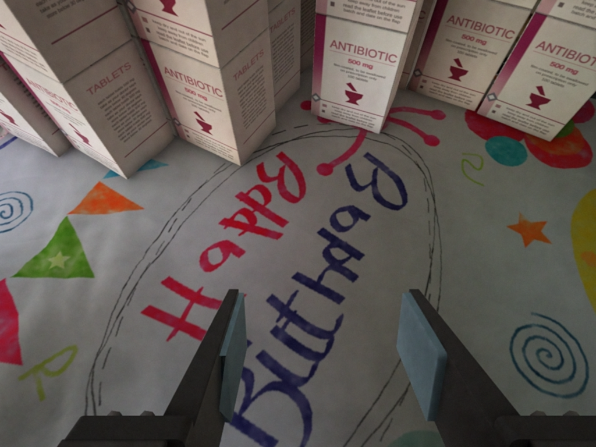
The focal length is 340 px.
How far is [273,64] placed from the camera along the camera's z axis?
28.4 cm

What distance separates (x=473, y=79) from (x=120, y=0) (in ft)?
0.943

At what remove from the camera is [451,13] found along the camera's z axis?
27.5cm

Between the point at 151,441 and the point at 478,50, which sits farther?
the point at 478,50

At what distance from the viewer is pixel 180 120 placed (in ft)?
0.939

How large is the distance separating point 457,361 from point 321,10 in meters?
0.243

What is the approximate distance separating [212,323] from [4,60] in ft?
0.836

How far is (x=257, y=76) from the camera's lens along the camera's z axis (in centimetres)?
25.4

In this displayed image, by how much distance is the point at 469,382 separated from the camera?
9.4 centimetres

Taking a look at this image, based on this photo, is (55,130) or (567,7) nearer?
(567,7)

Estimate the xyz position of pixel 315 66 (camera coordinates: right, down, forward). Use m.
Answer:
(0.015, -0.132, 0.282)

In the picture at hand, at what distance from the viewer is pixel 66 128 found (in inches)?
10.75

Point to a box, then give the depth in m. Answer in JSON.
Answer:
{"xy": [358, 75], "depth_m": 0.274}

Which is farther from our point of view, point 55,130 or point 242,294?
point 55,130

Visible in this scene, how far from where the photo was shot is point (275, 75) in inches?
11.59

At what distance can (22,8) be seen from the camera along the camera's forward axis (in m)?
0.172

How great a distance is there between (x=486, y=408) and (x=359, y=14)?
244mm

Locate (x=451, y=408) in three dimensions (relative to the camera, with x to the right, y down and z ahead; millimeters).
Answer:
(47, 57, 104)
